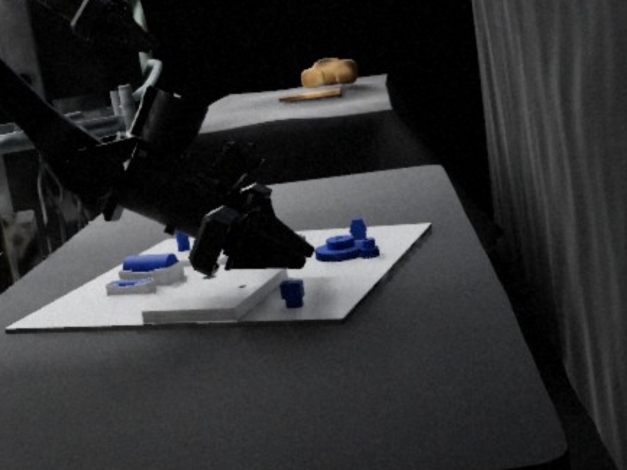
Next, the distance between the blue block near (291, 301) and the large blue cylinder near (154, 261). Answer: About 0.24 m.
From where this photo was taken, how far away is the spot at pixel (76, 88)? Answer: About 2.49 m.
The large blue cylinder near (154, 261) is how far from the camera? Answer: About 1.20 m.
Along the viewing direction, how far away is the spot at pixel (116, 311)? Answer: About 1.12 m.
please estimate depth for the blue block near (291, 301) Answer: About 1.03 m.
